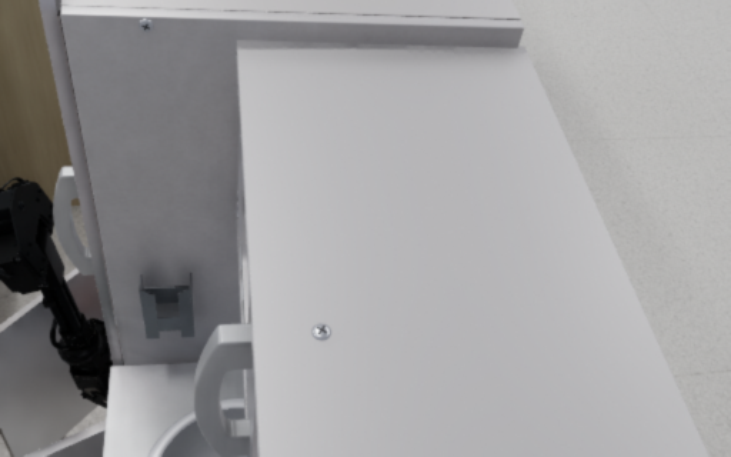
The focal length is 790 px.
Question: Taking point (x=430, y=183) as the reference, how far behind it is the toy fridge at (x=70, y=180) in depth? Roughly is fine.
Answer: 18 centimeters more distance.

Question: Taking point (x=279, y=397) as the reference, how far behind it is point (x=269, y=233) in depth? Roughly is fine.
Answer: 6 centimeters more distance.

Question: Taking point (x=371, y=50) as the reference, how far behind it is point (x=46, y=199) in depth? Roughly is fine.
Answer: 27 centimeters more distance.

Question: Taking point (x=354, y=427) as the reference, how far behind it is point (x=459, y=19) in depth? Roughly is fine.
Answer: 19 centimeters more distance.

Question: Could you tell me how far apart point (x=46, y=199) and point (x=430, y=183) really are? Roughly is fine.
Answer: It's about 49 centimeters.

